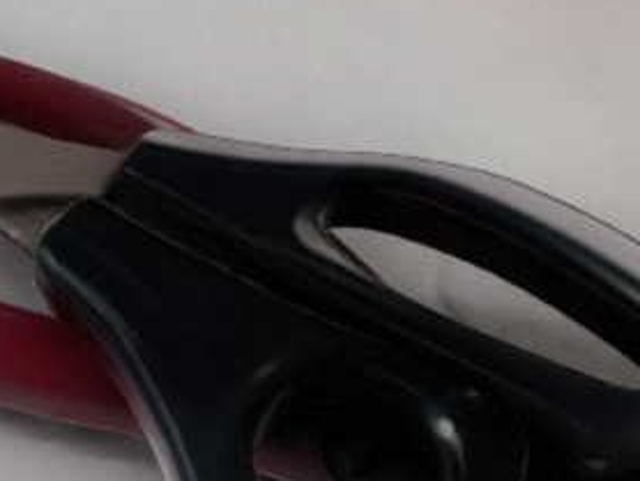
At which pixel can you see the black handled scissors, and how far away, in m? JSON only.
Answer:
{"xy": [249, 277], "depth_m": 0.393}

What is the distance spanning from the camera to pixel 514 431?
36.9 centimetres

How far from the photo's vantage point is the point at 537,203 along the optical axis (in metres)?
0.392

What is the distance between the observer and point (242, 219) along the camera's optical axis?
39.4 cm

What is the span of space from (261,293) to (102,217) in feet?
0.093

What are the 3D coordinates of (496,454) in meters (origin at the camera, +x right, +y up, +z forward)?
(0.024, -0.030, 0.367)

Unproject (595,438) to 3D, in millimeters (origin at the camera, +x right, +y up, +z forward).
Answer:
(38, -27, 364)

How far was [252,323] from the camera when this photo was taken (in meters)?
0.382

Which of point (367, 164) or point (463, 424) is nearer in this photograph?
point (463, 424)

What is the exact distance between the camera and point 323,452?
0.382 m

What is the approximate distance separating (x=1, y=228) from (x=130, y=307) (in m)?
0.031

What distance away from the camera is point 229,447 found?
1.207 feet

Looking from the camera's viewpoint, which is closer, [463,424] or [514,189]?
[463,424]

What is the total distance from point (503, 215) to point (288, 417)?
1.72 inches

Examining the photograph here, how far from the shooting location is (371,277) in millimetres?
385

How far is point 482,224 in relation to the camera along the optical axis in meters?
0.391
